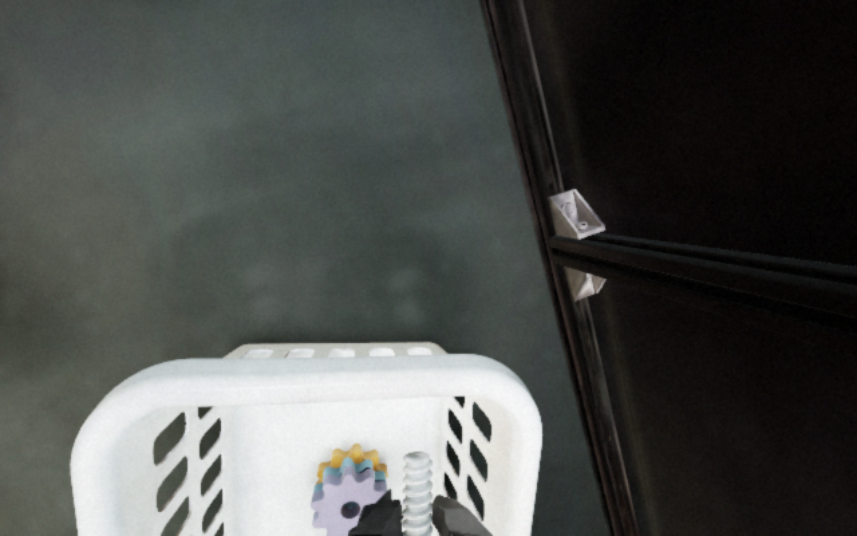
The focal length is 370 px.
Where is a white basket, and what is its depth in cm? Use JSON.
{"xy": [292, 429], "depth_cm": 27.0}
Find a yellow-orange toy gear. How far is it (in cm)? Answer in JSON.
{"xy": [338, 458], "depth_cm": 27.0}
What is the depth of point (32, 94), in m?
0.215
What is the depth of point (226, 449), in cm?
24.9
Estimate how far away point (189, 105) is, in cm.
23.0
